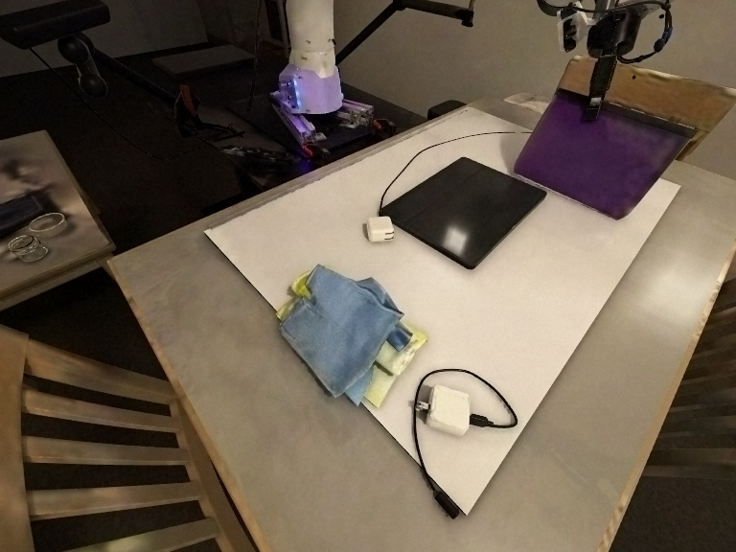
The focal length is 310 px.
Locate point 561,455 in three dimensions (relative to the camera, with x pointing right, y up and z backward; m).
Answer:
(0.225, -0.210, -0.365)

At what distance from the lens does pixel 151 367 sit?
120.6cm

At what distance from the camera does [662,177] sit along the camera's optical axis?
2.530 feet

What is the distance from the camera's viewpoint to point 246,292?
508 millimetres

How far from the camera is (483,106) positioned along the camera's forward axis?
1.033 meters

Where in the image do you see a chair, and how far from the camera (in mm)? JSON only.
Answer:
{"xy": [25, 353], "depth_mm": 385}

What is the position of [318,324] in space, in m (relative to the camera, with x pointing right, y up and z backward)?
(-0.067, -0.066, -0.427)

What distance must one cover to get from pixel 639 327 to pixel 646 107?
817 mm

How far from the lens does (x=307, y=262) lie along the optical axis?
0.546 metres

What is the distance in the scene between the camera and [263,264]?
53.9cm

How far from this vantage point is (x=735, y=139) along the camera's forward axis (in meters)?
1.291

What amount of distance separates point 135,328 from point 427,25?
233.8 cm

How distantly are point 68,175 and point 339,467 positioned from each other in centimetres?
160.1

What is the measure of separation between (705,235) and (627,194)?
0.181 m

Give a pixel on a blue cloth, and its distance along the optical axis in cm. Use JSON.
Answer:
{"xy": [340, 354], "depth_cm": 39.9}

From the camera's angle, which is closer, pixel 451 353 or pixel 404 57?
pixel 451 353

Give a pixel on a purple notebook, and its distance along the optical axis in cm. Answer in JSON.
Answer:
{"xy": [624, 158], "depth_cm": 62.5}

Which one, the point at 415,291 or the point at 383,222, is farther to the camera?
the point at 383,222

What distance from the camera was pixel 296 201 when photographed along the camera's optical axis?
0.654m

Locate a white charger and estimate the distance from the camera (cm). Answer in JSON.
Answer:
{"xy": [383, 225], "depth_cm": 57.3}

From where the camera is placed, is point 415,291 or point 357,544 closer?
point 357,544
